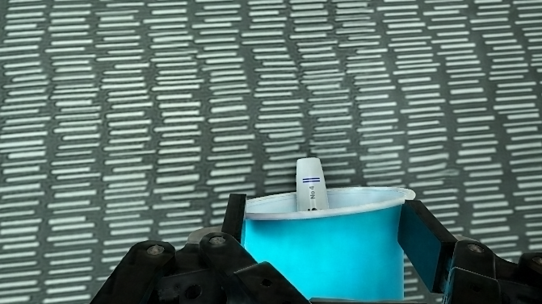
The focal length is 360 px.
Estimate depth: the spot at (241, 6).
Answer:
265mm
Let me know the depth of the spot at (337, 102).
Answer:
254mm
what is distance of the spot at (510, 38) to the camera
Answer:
269mm
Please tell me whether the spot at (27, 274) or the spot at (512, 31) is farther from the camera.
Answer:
The spot at (512, 31)
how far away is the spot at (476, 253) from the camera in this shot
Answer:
115mm
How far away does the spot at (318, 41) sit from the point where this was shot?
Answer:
262mm
